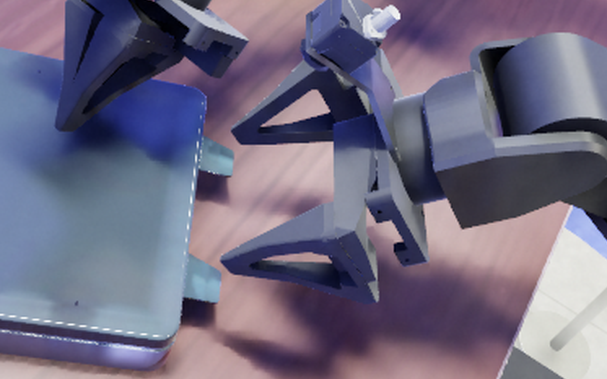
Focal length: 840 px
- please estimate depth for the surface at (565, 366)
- Approx. 1455 mm.
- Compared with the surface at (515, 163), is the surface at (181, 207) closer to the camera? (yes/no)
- No.
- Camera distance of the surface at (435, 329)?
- Approx. 534 mm.
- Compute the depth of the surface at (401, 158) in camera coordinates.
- Approx. 411 mm.
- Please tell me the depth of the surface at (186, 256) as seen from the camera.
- Approx. 470 mm.
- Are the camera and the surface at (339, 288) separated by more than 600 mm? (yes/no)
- No.
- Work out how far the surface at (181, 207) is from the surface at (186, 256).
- Approx. 33 mm.
